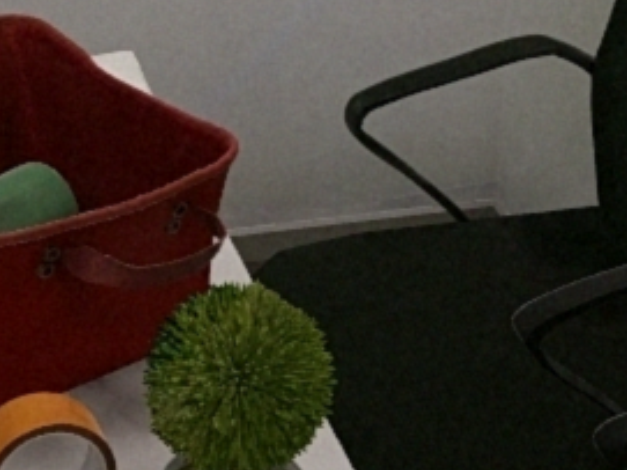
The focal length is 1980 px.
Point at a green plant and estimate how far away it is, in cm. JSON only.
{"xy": [234, 399], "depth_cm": 120.9}
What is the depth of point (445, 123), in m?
3.119
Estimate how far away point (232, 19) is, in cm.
299.0
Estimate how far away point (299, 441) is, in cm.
122.5
